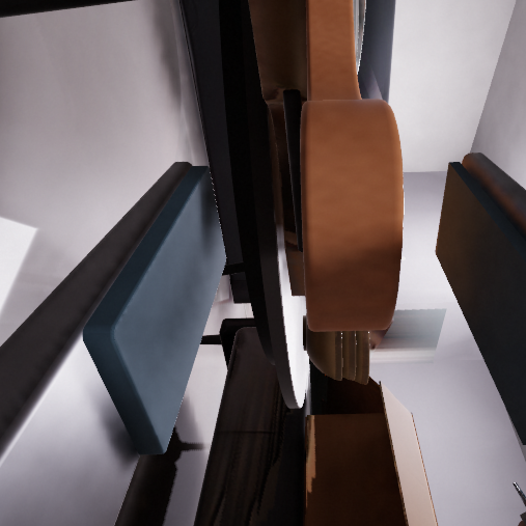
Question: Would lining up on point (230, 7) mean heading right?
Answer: no

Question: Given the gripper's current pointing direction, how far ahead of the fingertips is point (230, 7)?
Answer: 0.236 m

